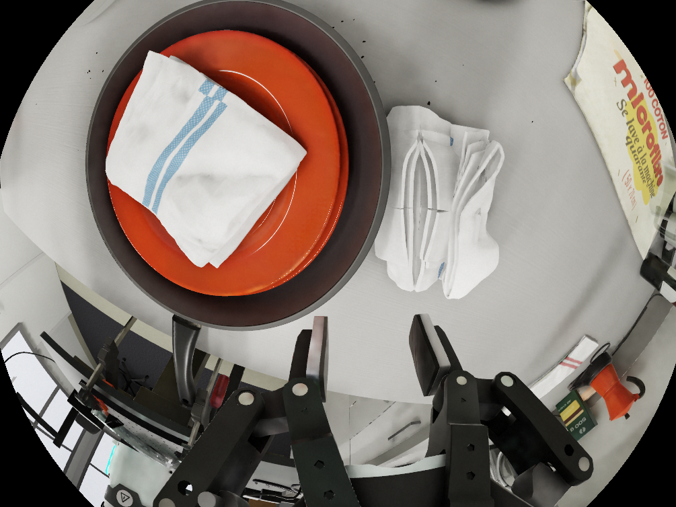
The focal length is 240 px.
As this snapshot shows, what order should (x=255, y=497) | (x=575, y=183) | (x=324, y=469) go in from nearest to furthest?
(x=324, y=469)
(x=575, y=183)
(x=255, y=497)

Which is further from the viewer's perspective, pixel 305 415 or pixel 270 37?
pixel 270 37

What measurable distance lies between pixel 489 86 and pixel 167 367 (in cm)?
68.2

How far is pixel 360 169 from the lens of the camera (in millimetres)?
194

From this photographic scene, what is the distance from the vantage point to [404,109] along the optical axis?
16.5 centimetres

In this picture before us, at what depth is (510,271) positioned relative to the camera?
0.26 metres

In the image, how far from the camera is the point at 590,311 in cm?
30.4

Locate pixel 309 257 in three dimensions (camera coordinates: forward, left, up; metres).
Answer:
(0.220, 0.026, -0.004)

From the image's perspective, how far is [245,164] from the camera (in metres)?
0.16

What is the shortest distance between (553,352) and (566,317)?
0.12 metres

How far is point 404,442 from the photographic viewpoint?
0.58m

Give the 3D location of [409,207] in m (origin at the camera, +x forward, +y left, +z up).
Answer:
(0.181, -0.055, 0.036)

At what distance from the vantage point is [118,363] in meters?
0.28

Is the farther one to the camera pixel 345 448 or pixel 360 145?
pixel 345 448

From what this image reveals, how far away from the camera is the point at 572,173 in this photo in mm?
195

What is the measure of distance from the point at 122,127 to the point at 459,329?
459mm

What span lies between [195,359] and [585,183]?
76.4 cm
